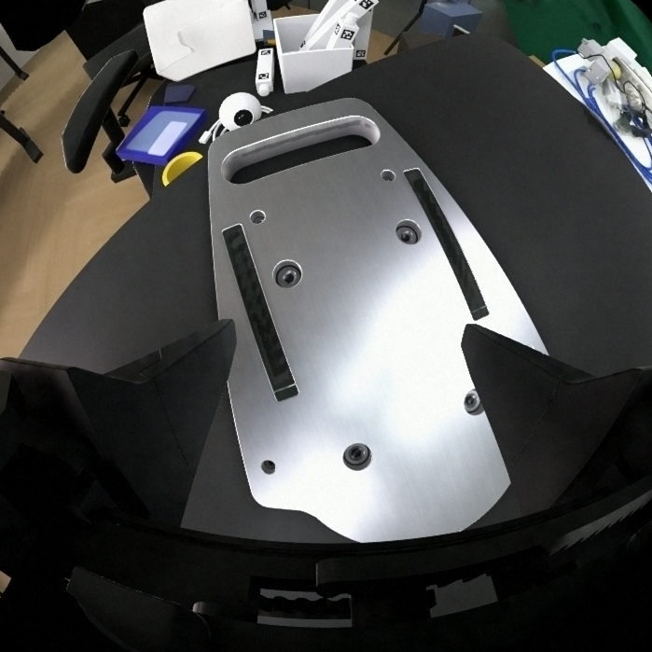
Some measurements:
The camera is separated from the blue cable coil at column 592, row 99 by 240 mm.
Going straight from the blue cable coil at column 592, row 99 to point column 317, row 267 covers 508 mm.
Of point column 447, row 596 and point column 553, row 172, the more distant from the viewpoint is point column 553, row 172.
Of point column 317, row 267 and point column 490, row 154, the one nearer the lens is point column 317, row 267.
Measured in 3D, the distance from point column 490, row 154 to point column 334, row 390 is 212 mm.
